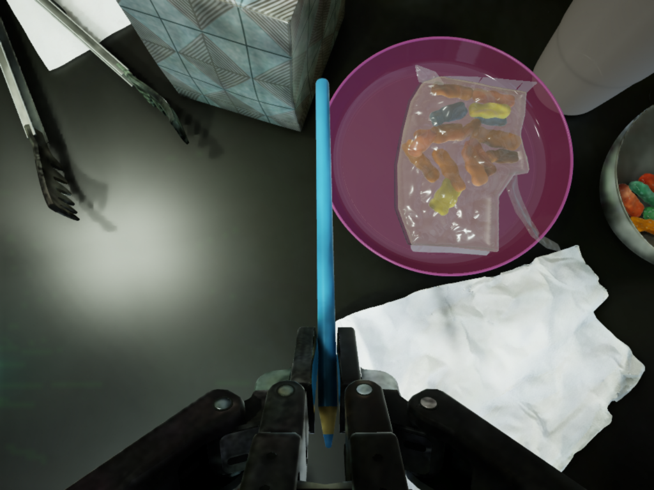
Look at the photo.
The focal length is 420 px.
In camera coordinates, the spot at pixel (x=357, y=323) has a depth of 11 inches.
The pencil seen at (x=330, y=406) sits 6 inches from the camera.
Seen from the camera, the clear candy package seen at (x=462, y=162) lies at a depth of 12 inches.
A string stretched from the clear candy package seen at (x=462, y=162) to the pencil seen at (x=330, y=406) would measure 9 inches.
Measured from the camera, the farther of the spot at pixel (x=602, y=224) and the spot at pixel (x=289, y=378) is the spot at pixel (x=602, y=224).
